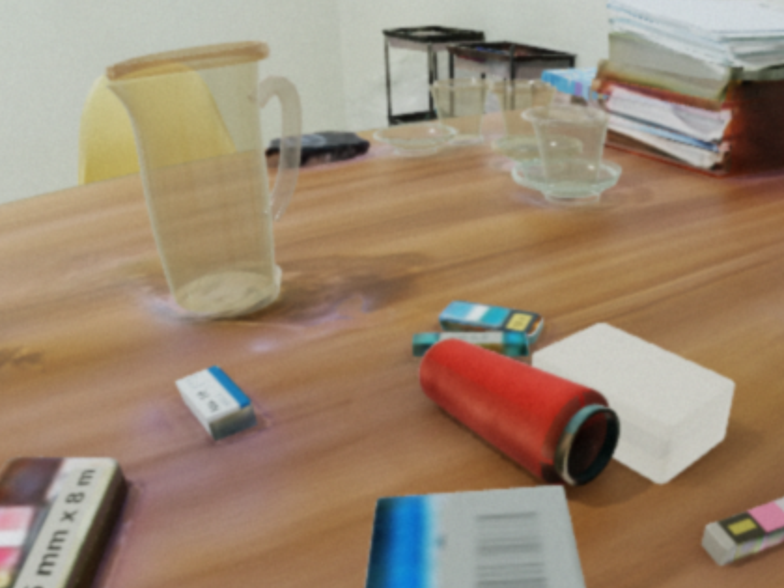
The actual distance between the pitcher near <183, 189> and the flat printed case near <71, 512> is close to 9.8 inches.
Of the pitcher and the red cylinder near <519, 424>, the camera is closer to the red cylinder.
The physical width of the red cylinder near <519, 424> comes out to 1.8 inches.
From the look of it, the flat printed case near <71, 512> is 12.0 inches from the camera.
